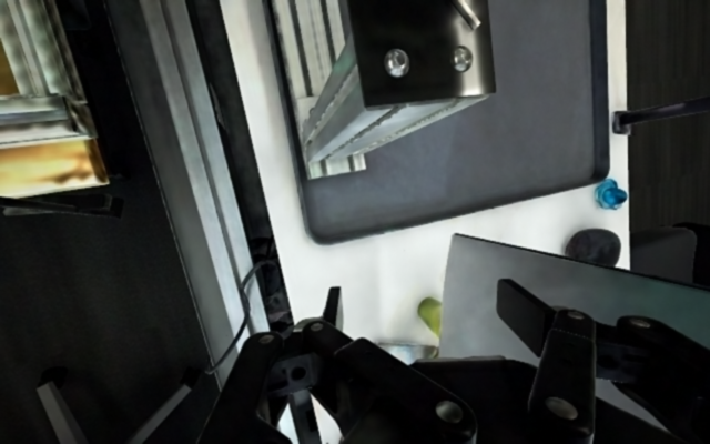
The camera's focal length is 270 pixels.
**How far is it from the fingertips to the point at (364, 134)?**
Close to 4.8in.

**Along the approach direction, how far must the gripper still advance to reach the point at (331, 59)?**
9.5in ahead.

**how far forward along the tool axis is the point at (454, 304) relative to the finger tips**
I'd say 6.2in.

